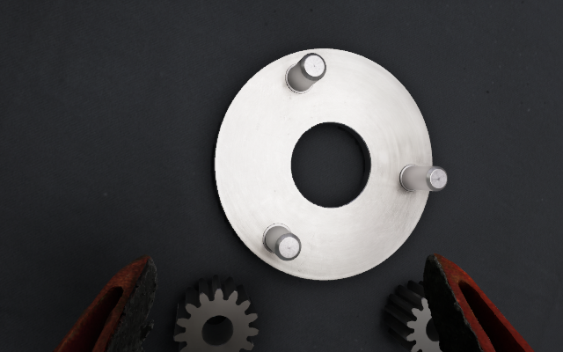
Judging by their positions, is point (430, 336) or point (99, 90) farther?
point (430, 336)

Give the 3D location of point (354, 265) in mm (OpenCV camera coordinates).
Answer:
(44, 54, 213)

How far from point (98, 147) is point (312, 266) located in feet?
0.444

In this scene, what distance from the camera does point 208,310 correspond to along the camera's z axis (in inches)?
6.91

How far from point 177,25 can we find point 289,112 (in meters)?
0.078

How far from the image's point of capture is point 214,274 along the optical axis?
201 mm

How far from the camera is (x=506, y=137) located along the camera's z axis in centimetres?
24.8

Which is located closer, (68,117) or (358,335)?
(68,117)

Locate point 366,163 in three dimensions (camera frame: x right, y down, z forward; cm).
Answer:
(5.3, -0.8, 22.0)

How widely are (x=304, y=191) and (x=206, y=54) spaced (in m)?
0.097

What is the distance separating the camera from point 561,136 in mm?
260

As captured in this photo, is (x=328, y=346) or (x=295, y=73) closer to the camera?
(x=295, y=73)

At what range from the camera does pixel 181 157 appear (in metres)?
0.196

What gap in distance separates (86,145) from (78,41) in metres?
0.054

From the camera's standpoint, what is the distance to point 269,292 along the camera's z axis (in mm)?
209

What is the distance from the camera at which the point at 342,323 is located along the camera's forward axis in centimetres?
22.1

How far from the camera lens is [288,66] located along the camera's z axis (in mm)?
201
